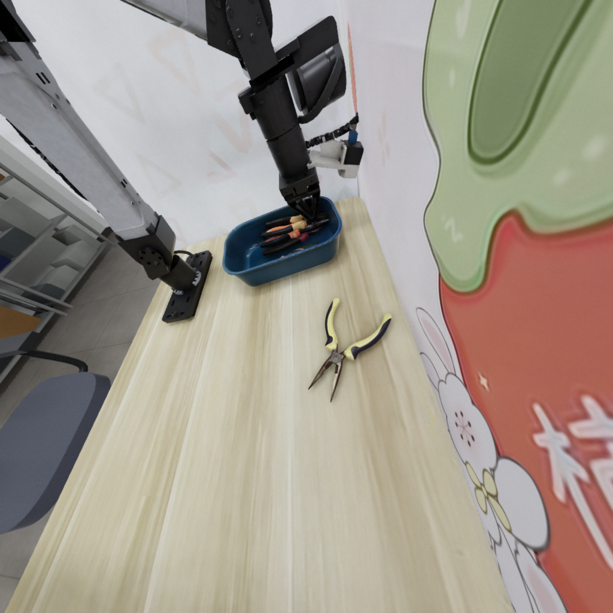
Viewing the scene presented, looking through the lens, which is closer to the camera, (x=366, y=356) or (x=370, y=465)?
(x=370, y=465)

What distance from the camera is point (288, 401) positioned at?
0.896 ft

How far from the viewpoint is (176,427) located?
0.300m

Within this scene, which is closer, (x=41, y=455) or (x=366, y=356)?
(x=366, y=356)

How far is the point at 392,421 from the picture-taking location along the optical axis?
0.228 m

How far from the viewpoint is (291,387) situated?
11.11 inches

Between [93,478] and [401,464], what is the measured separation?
44.5 centimetres

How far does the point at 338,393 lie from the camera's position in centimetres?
26.0

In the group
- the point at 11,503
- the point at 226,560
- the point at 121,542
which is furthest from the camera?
the point at 11,503

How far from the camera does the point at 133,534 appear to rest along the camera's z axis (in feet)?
0.799

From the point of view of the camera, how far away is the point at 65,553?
25.4 cm

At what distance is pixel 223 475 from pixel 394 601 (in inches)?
7.97

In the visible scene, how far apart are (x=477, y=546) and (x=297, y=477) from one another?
0.168 meters

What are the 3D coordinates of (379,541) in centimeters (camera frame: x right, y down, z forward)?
(6.9, 22.3, 18.4)

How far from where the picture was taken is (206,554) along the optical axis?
21.4 centimetres

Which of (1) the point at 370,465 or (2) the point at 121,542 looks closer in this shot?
(1) the point at 370,465

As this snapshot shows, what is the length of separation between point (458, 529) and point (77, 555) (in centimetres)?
45.3

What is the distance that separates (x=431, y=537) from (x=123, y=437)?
43.5cm

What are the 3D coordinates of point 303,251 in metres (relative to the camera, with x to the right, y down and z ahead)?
(-0.005, -0.094, 0.332)

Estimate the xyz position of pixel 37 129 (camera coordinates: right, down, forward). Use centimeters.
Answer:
(-30.3, -20.0, 21.8)

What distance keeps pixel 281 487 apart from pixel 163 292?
0.497 meters

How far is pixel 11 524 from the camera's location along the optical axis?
0.572m

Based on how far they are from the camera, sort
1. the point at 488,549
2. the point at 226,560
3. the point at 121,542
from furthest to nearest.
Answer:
1. the point at 121,542
2. the point at 226,560
3. the point at 488,549
